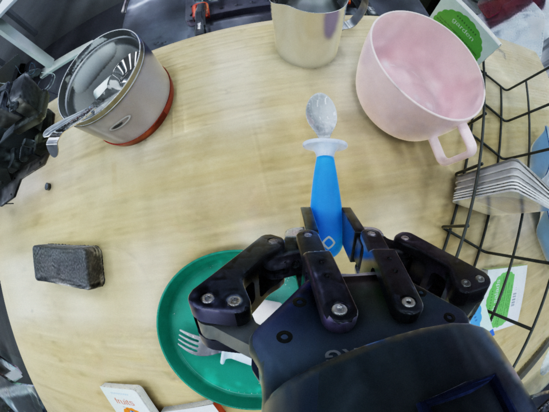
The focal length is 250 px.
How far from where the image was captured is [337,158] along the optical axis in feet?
0.806

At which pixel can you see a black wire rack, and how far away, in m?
(480,248), 0.227 m

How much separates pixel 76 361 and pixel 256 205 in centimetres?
36.9

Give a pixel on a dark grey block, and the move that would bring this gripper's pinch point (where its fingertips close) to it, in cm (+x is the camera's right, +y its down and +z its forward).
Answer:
(59, 259), offset (-30.0, 5.5, 4.5)

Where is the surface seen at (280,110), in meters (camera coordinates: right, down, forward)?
(0.007, -0.102, 0.252)

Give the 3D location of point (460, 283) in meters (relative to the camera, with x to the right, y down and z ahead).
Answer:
(0.079, 0.033, 0.081)

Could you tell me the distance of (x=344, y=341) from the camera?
0.067m

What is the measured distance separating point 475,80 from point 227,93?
0.270 m

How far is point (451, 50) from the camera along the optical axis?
0.592ft

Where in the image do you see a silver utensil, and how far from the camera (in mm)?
(115,86), 203 mm

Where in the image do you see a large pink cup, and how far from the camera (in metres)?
(428,82), 0.237 metres

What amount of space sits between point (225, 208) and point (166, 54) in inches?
8.87

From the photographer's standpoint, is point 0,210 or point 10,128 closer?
point 10,128

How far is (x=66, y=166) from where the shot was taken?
0.847 ft

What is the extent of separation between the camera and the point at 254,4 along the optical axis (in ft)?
1.001

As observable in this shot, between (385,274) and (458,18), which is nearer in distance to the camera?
(385,274)

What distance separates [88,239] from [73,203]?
0.056m

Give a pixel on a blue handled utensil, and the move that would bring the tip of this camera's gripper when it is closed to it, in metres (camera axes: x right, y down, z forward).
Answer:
[324, 170], offset (-0.002, -0.034, -0.007)

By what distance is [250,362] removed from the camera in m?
0.209

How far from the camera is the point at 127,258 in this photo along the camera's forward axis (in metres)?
0.245

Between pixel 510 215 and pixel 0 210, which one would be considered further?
pixel 0 210

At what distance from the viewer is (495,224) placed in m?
0.233
